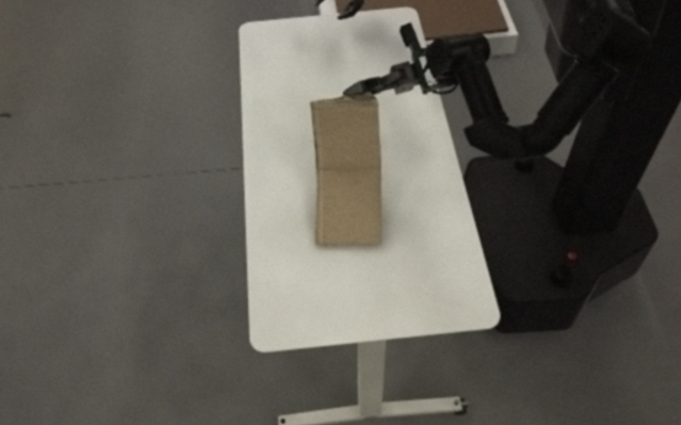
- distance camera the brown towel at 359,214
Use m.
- ~1.80 meters
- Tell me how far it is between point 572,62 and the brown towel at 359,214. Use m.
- ~0.64 meters
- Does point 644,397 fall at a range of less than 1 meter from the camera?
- no
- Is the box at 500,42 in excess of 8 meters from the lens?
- no
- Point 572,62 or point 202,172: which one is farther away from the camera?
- point 202,172
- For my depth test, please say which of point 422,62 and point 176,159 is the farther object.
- point 176,159
